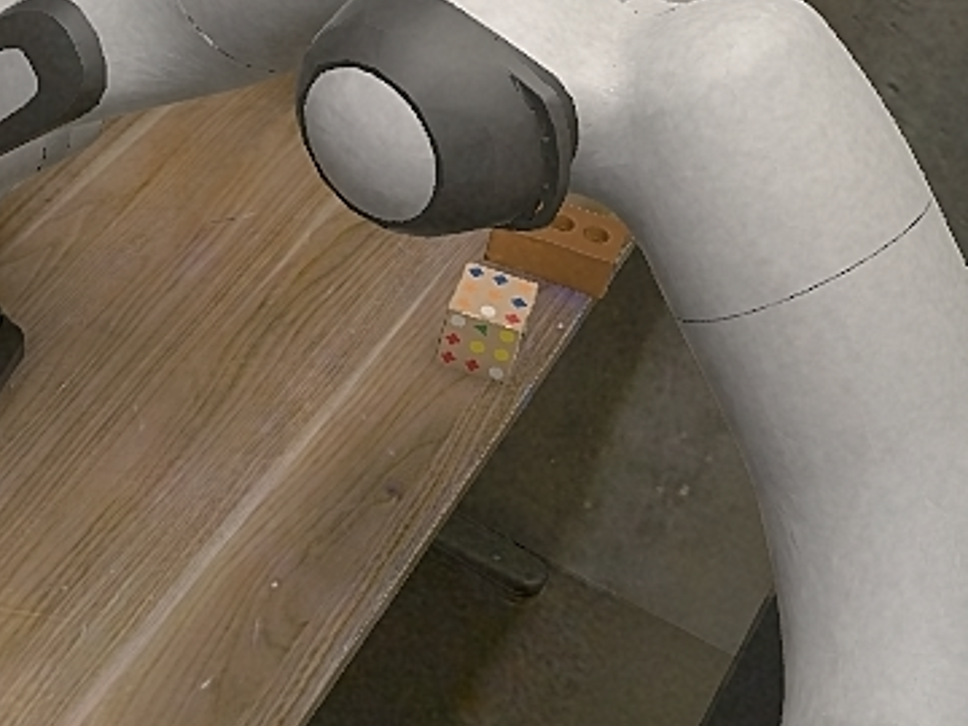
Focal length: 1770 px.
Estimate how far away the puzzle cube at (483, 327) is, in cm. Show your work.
True span: about 8.0 cm
Edges: (468, 373), (502, 271)
Span in the image = sqrt((502 - 468)^2 + (373 - 271)^2) = 108 px
Distance = focal length * true span / span in the image = 1770 * 8.0 / 108 = 131.1 cm
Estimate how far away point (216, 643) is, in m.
1.119
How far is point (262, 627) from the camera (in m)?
1.132
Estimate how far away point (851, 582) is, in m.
0.688
